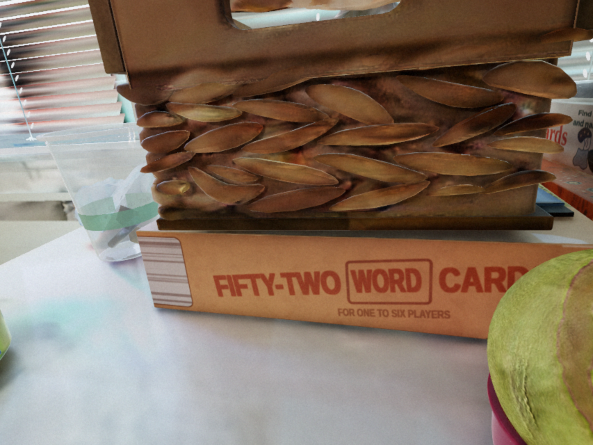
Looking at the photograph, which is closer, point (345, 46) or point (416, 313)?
point (345, 46)

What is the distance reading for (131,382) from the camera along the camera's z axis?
0.18 metres

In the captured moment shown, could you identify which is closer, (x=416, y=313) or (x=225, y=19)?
(x=225, y=19)

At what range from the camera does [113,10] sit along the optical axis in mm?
148

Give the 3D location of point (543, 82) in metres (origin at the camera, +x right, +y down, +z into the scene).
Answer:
(0.089, -0.051, 0.126)

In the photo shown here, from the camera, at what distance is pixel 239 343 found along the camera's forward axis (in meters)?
0.20

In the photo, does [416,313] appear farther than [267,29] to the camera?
Yes

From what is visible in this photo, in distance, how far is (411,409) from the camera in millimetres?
147

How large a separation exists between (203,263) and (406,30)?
0.16 metres

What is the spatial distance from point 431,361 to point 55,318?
0.23 meters

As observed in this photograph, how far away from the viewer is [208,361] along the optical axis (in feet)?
0.61

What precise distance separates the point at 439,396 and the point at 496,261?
0.218 ft

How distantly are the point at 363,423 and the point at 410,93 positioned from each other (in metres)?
0.14

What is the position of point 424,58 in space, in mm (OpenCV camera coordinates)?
(48, -61, 131)

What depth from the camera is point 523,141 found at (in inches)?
5.28

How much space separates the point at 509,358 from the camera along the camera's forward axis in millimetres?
88

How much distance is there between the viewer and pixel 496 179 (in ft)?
0.48

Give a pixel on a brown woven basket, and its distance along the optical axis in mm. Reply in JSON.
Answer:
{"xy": [409, 76], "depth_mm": 137}
